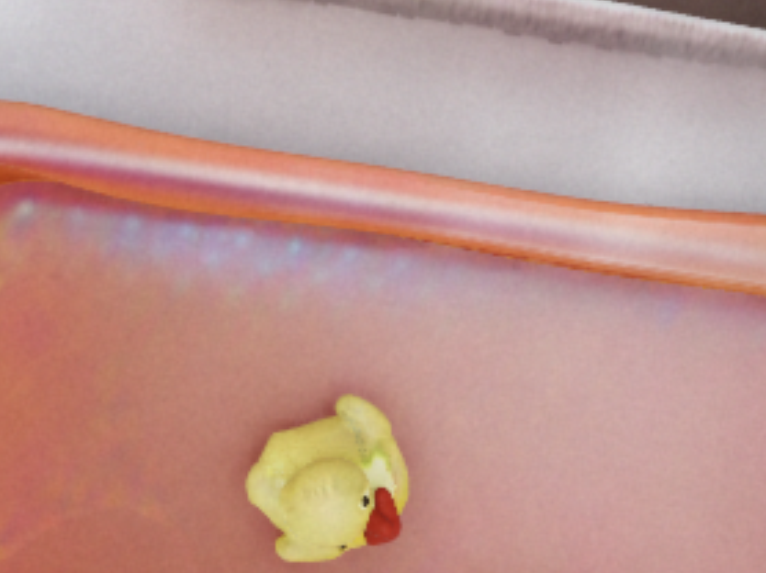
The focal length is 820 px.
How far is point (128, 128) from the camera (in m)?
0.158
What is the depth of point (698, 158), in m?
0.178
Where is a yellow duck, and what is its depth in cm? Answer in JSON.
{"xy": [323, 477], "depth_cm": 14.9}
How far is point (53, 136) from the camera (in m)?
0.157
